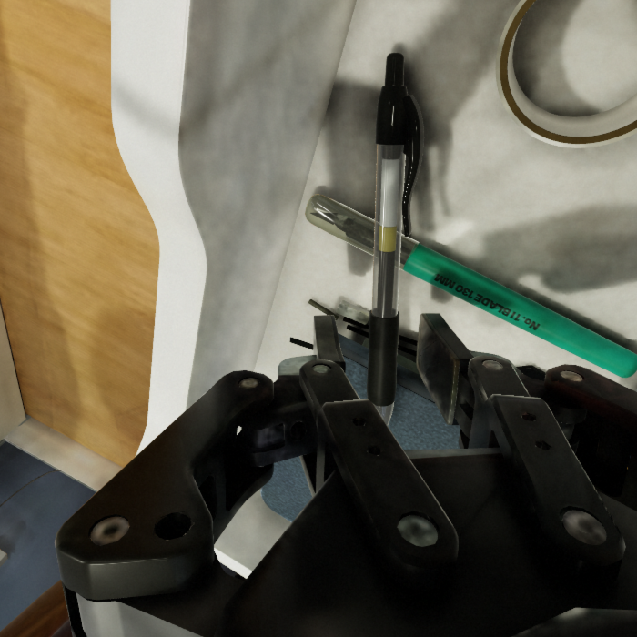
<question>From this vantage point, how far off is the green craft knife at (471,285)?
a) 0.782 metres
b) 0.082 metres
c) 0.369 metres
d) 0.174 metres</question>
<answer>d</answer>
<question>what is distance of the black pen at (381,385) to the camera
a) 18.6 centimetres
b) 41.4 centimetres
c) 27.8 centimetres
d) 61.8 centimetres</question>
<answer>a</answer>
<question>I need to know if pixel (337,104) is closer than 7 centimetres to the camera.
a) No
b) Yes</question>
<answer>a</answer>
